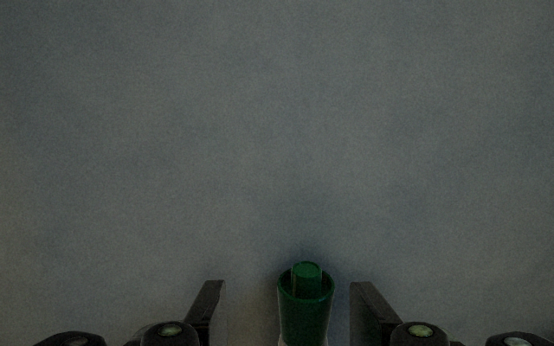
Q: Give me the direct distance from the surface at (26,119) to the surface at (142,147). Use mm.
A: 35
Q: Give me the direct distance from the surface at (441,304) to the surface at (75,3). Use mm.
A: 153
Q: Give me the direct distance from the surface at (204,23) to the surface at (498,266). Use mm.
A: 125
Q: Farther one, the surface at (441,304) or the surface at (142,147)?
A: surface at (441,304)
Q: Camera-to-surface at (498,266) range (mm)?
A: 154
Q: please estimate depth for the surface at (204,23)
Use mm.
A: 123
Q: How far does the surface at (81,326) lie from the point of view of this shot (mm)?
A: 166
